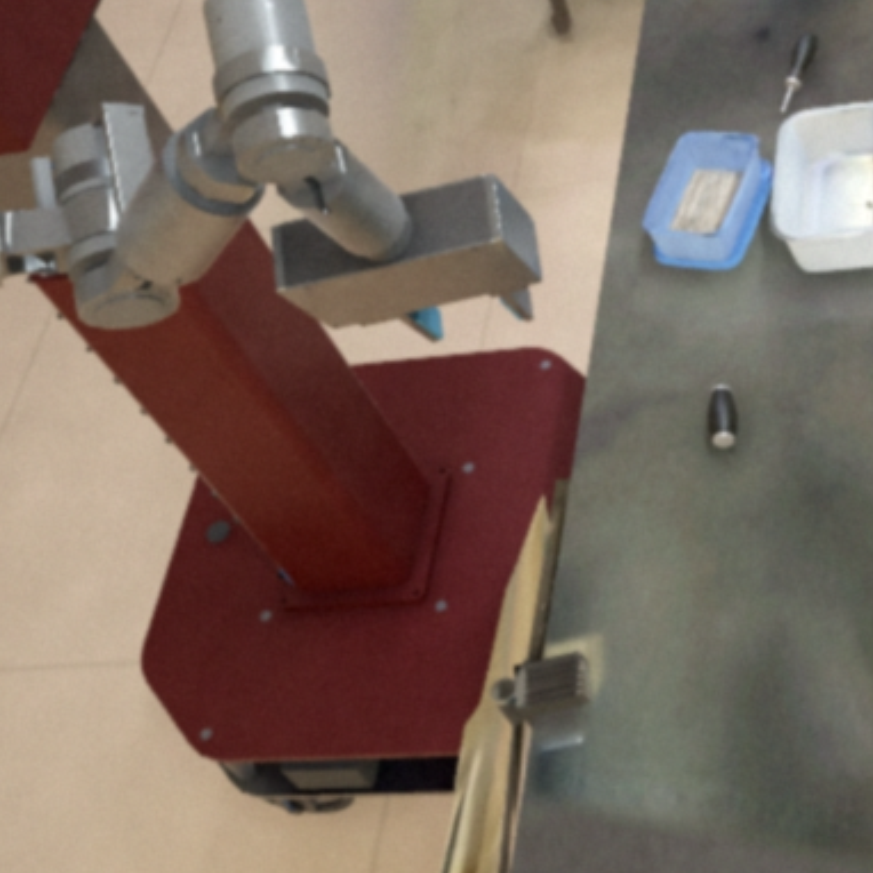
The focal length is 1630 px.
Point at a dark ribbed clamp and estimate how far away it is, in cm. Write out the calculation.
Position in the image: (545, 677)
Edges: (498, 707), (587, 669)
Span in the image = sqrt((587 - 498)^2 + (707 - 669)^2) = 97 px
Physical span: about 6.5 cm
Depth = focal length * physical span / span in the image = 1630 * 6.5 / 97 = 109.2 cm
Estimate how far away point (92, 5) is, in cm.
124.6
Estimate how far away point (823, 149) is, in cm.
133.9
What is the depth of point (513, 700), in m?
1.092
